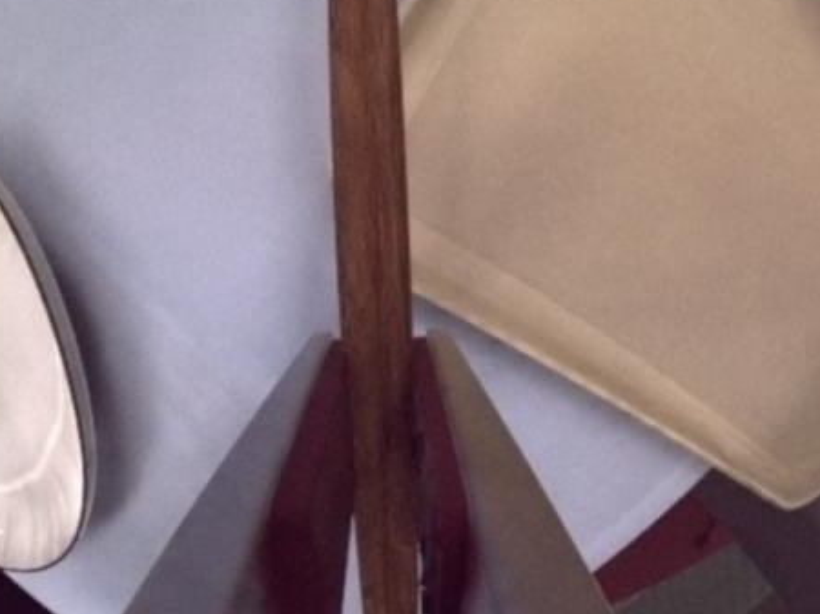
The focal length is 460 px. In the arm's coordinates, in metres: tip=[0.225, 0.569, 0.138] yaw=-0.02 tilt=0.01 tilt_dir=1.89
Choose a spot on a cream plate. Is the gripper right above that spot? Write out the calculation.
Cream plate: pixel (4, 427)
Going straight down, the gripper lands at: (385, 309)
Gap right in the picture ≈ -0.157 m
Gap up in the picture ≈ -0.039 m
Picture right, in the arm's axes = (cos(yaw), sin(yaw)) = (cos(-0.02), sin(-0.02)) = (1.000, -0.020)
Picture up, in the arm's axes = (-sin(yaw), cos(yaw)) = (0.020, 1.000)
Move = gap right · picture right + gap up · picture up = -0.157 · (1.000, -0.020) + (-0.039) · (0.020, 1.000) = (-0.158, -0.036) m
Target = tip + move = (0.225, 0.569) + (-0.158, -0.036) = (0.067, 0.533) m
Distance to move = √((-0.158)² + (-0.036)²) = 0.162 m
Lined up (within 0.02 m)? 0.162 ≥ 0.02, so no
